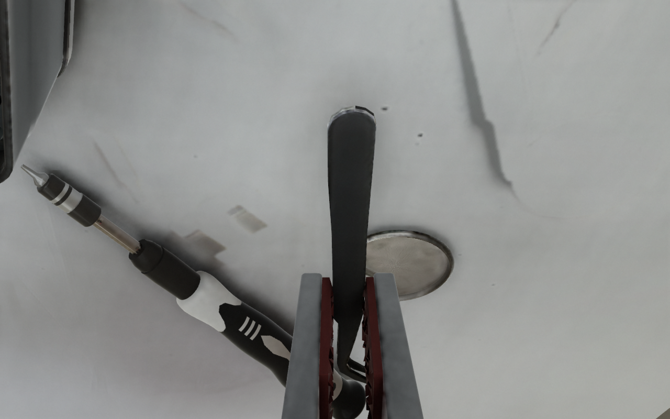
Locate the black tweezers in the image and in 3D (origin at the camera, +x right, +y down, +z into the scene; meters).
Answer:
(357,136), at (0.005, -0.015, 0.138)

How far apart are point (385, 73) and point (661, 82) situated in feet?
0.232

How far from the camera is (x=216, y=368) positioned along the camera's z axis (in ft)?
0.935

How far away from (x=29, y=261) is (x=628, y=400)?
26.6 centimetres

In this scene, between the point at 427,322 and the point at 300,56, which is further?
the point at 427,322

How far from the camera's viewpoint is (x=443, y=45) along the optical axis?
0.523ft

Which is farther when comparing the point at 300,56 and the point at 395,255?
the point at 395,255

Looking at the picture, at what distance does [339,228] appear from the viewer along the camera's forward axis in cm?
15.6

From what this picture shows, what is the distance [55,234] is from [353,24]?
0.408ft

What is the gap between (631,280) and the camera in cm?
23.4

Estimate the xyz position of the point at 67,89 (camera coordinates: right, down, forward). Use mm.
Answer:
(-69, -31, 170)

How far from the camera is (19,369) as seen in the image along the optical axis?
28.6 cm

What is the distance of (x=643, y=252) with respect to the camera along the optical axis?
0.728 ft

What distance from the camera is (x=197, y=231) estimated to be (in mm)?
214

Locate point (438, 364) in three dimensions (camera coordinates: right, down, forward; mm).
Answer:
(45, 67, 282)

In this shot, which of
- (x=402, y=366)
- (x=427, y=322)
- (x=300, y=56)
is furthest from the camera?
(x=427, y=322)

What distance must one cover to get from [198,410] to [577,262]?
19.2cm

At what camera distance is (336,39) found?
0.520 ft
